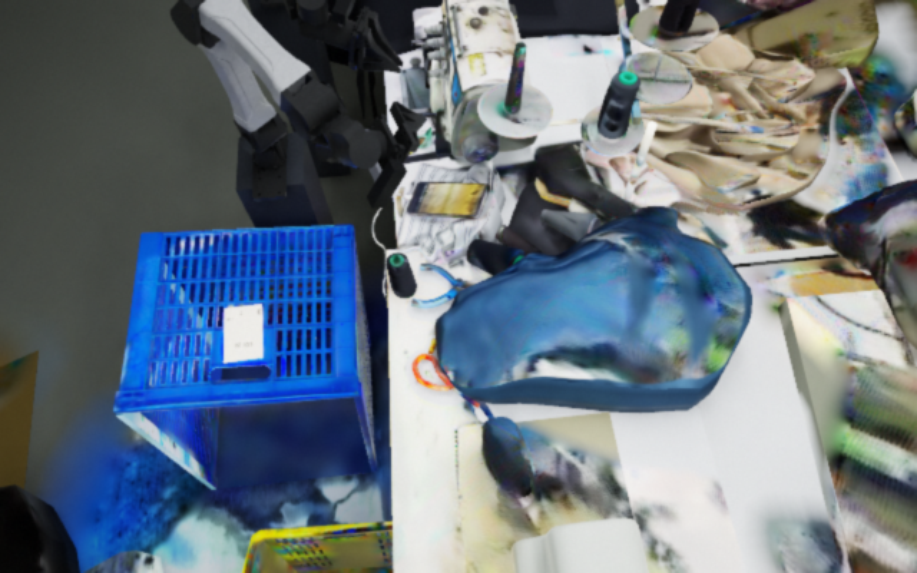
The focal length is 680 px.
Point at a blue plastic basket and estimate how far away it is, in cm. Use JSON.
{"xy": [305, 436], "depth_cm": 190.3}
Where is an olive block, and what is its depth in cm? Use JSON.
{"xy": [794, 32], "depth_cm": 151.6}
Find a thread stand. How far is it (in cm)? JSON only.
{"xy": [665, 79], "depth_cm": 121.1}
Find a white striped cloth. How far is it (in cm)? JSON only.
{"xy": [421, 234], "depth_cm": 133.0}
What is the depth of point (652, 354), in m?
1.102
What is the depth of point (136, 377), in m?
1.267
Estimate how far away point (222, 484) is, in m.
1.844
